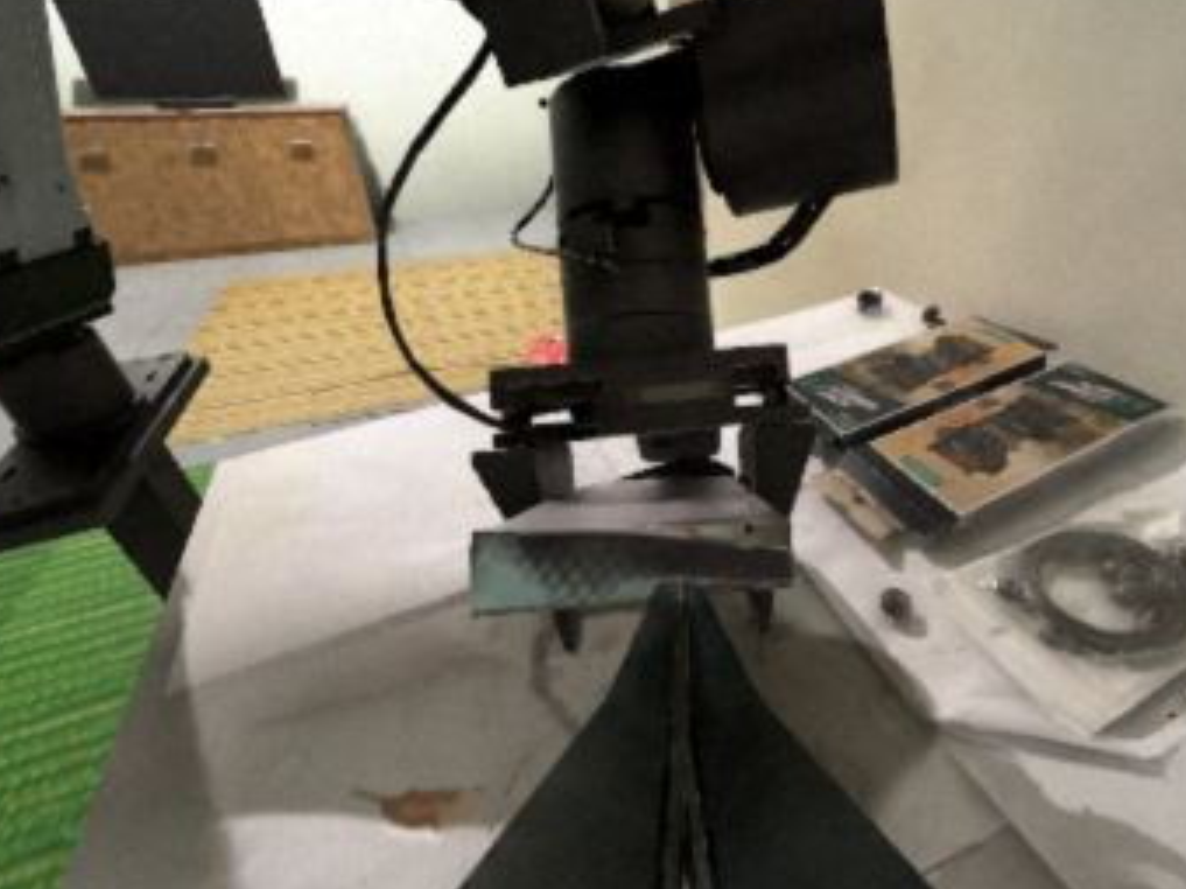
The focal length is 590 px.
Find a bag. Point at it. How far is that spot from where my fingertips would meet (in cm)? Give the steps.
Where the fingertips would meet: pixel (673, 617), depth ≈ 9.7 cm
Bag: pixel (1124, 614), depth ≈ 24.9 cm
Ahead = object depth − fingertip depth = 24.9 − 9.7 = 15.2 cm
Right of the fingertips ≈ 19.1 cm
Down from the fingertips ≈ 5.5 cm
Straight-line distance = √(ahead² + right² + down²) = √(15.2² + 19.1² + 5.5²) = 25.0 cm
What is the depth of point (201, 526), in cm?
35.0
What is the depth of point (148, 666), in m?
0.271
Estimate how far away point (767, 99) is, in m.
0.185
